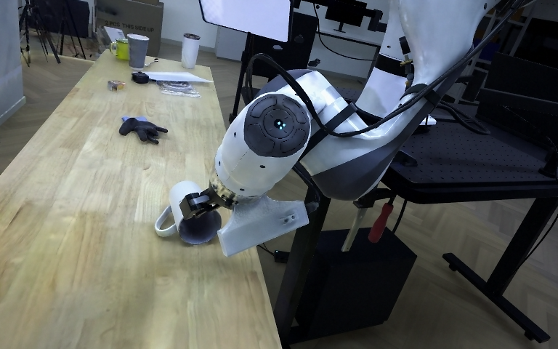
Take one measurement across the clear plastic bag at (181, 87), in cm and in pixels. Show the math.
Real size ≈ 15.0 cm
Endpoints: (157, 85), (195, 89)
Apparent size = √((195 − 157)² + (89 − 85)²) = 38 px
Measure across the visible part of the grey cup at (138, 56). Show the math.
Real size ≈ 15.8 cm
Endpoints: (138, 34), (138, 70)
Apparent size = 70 − 34 = 36 px
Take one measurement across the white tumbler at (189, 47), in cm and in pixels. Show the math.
Real size ≈ 16.8 cm
Endpoints: (187, 68), (192, 34)
Apparent size = √((192 − 187)² + (68 − 34)²) = 34 px
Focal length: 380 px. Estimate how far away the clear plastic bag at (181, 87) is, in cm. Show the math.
Depth = focal length × real size / apparent size = 380 × 15.0 / 38 = 150.0 cm
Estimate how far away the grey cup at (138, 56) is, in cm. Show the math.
Depth = focal length × real size / apparent size = 380 × 15.8 / 36 = 166.8 cm
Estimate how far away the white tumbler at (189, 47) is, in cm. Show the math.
Depth = focal length × real size / apparent size = 380 × 16.8 / 34 = 187.8 cm
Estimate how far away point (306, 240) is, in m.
1.126
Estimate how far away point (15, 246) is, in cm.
63.1
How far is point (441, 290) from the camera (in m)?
1.922
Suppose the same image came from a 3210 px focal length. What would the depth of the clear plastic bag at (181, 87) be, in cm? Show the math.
Depth = focal length × real size / apparent size = 3210 × 15.0 / 38 = 1267.1 cm
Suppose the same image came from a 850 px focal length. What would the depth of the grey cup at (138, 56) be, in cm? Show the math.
Depth = focal length × real size / apparent size = 850 × 15.8 / 36 = 373.1 cm
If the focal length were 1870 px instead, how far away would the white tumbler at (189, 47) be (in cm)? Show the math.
Depth = focal length × real size / apparent size = 1870 × 16.8 / 34 = 924.0 cm
